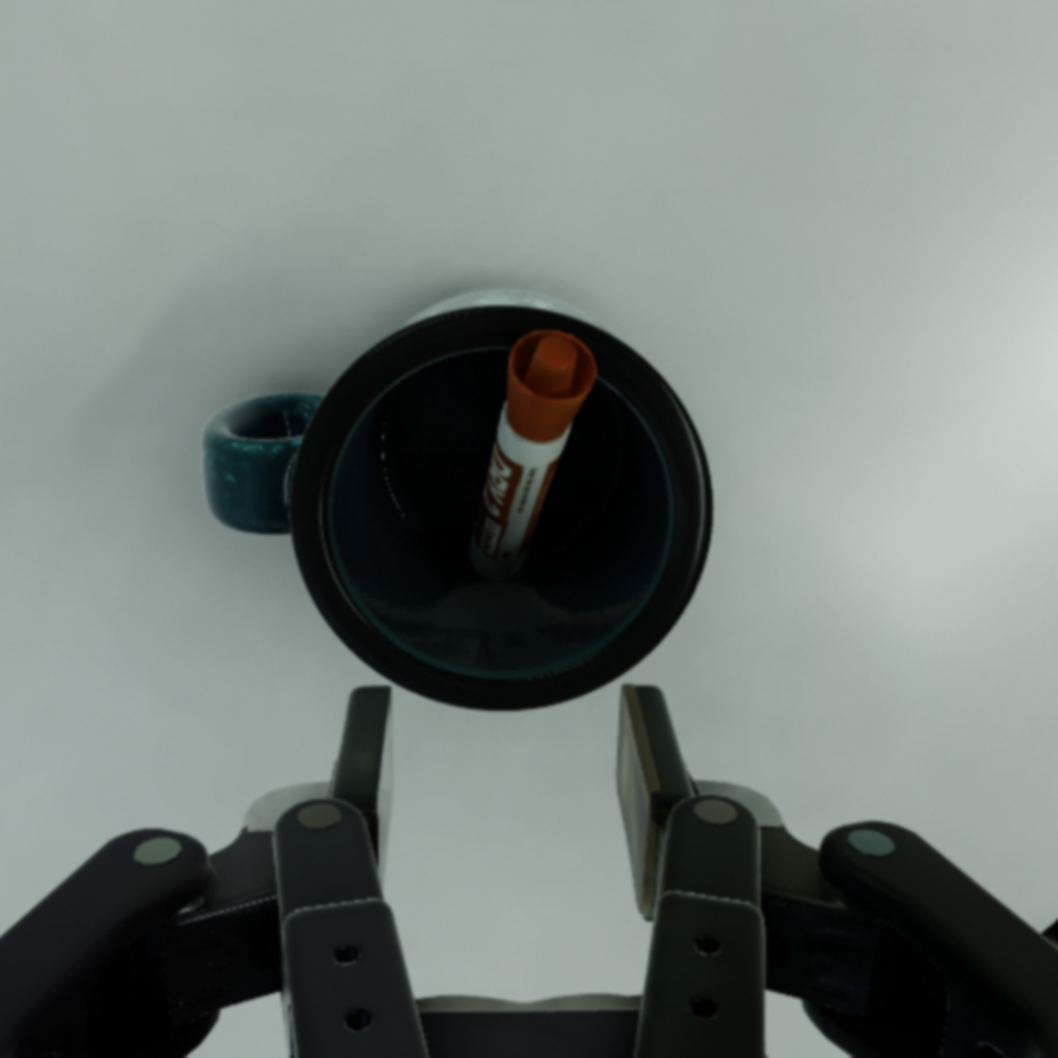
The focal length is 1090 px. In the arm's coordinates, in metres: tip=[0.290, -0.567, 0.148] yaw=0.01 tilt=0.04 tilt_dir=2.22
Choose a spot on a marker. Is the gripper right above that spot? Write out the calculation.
Marker: pixel (513, 513)
Spot straight below the gripper: (507, 527)
Gap right in the image: about 0.001 m
Gap up in the image: about 0.006 m
Image right, in the arm's axes = (cos(yaw), sin(yaw)) = (cos(0.01), sin(0.01)) = (1.000, 0.010)
Image up, in the arm's axes = (-sin(yaw), cos(yaw)) = (-0.010, 1.000)
Move = gap right * image right + gap up * image up = 0.001 * (1.000, 0.010) + 0.006 * (-0.010, 1.000) = (0.001, 0.006) m
New position = tip + move = (0.290, -0.567) + (0.001, 0.006) = (0.291, -0.561) m
Length of the move = sqrt(0.001^2 + 0.006^2) = 0.006 m
Lined up (within 0.02 m)? 0.006 < 0.02, so yes
